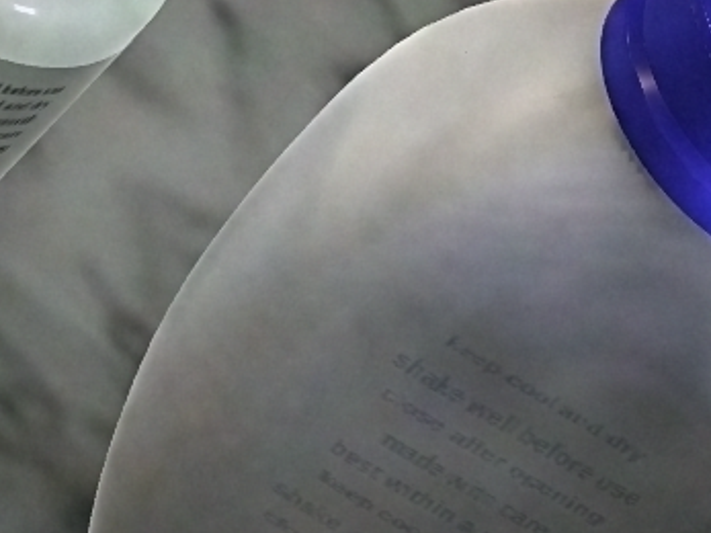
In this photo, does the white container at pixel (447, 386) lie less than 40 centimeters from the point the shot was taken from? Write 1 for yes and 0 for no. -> 0
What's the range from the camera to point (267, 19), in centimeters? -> 66.3 centimeters
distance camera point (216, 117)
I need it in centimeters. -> 64.2 centimeters
